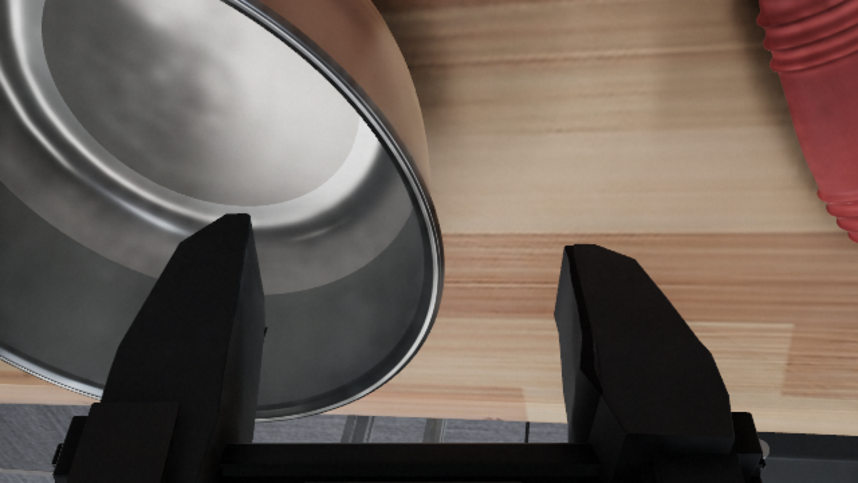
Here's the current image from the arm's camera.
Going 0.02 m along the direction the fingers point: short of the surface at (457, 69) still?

Yes

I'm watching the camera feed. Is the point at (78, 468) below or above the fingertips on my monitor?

Below

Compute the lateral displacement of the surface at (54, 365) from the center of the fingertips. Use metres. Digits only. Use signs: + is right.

-0.079

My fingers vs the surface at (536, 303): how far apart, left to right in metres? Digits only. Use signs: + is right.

0.030

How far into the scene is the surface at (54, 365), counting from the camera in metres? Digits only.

0.188

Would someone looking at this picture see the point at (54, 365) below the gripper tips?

Yes

